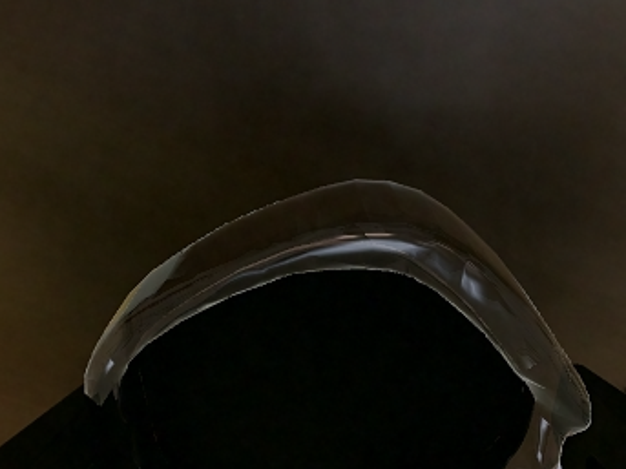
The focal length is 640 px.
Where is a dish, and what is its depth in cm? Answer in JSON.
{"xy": [271, 448], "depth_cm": 11.1}
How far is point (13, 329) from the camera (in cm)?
14.7
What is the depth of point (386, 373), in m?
0.102
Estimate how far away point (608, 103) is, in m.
0.122
